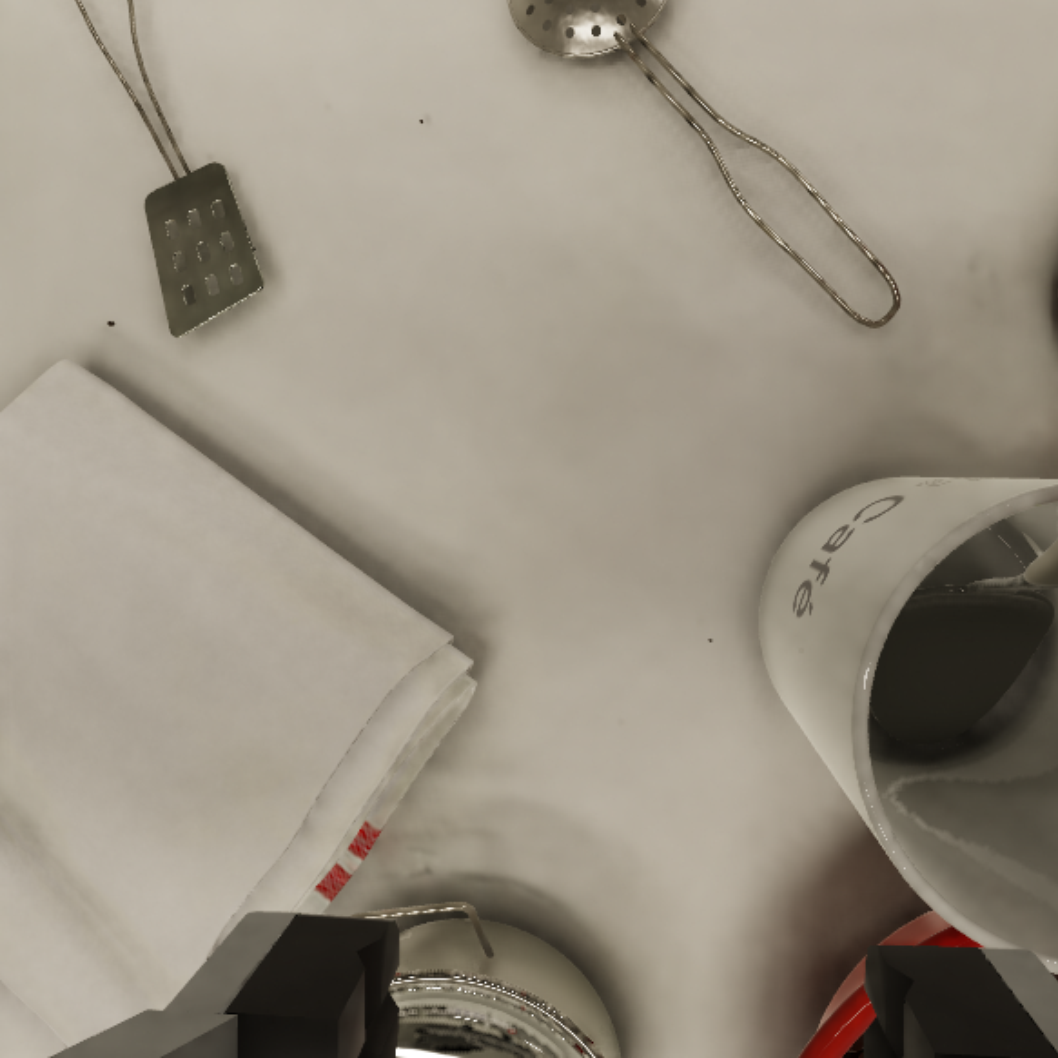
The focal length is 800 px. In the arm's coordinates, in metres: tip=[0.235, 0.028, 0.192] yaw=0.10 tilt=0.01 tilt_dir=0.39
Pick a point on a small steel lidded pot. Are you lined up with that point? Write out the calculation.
Small steel lidded pot: pixel (483, 946)
Where the gripper would land: (623, 655)
Gap right in the image ≈ -0.035 m
Gap up in the image ≈ -0.071 m
Image right, in the arm's axes = (cos(yaw), sin(yaw)) = (cos(0.10), sin(0.10)) = (0.995, 0.100)
Image up, in the arm's axes = (-sin(yaw), cos(yaw)) = (-0.100, 0.995)
Move = gap right · image right + gap up · image up = -0.035 · (0.995, 0.100) + (-0.071) · (-0.100, 0.995) = (-0.028, -0.074) m
Goal = tip + move = (0.235, 0.028) + (-0.028, -0.074) = (0.207, -0.046) m
Length of the move = √((-0.028)² + (-0.074)²) = 0.079 m
Lined up (within 0.02 m)? 0.079 ≥ 0.02, so no
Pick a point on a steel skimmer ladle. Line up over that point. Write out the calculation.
Steel skimmer ladle: pixel (608, 8)
Where the gripper would land: (623, 655)
Gap right in the image ≈ -0.008 m
Gap up in the image ≈ 0.176 m
Image right, in the arm's axes = (cos(yaw), sin(yaw)) = (cos(0.10), sin(0.10)) = (0.995, 0.100)
Image up, in the arm's axes = (-sin(yaw), cos(yaw)) = (-0.100, 0.995)
Move = gap right · image right + gap up · image up = -0.008 · (0.995, 0.100) + 0.176 · (-0.100, 0.995) = (-0.026, 0.174) m
Goal = tip + move = (0.235, 0.028) + (-0.026, 0.174) = (0.209, 0.202) m
Length of the move = √((-0.026)² + 0.174²) = 0.176 m
Lined up to begin with (within 0.02 m)? 0.176 ≥ 0.02, so no
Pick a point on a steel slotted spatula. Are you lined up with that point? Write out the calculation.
Steel slotted spatula: pixel (169, 196)
Where the gripper would land: (623, 655)
Gap right in the image ≈ -0.133 m
Gap up in the image ≈ 0.129 m
Image right, in the arm's axes = (cos(yaw), sin(yaw)) = (cos(0.10), sin(0.10)) = (0.995, 0.100)
Image up, in the arm's axes = (-sin(yaw), cos(yaw)) = (-0.100, 0.995)
Move = gap right · image right + gap up · image up = -0.133 · (0.995, 0.100) + 0.129 · (-0.100, 0.995) = (-0.145, 0.115) m
Goal = tip + move = (0.235, 0.028) + (-0.145, 0.115) = (0.090, 0.143) m
Length of the move = √((-0.145)² + 0.115²) = 0.185 m
Lined up (within 0.02 m)? 0.185 ≥ 0.02, so no
